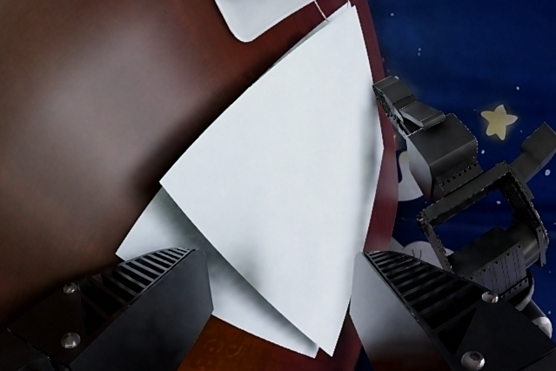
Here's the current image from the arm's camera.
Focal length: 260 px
fingertip-to-tan folder near (256, 10) distance: 4.7 inches.
axial distance tip to the surface at (411, 45): 10.5 inches.
distance from fingertips to the surface at (360, 44): 10.1 inches.
horizontal and vertical TCP correction for the surface at (411, 45): Right 7.1 inches / up 8.4 inches.
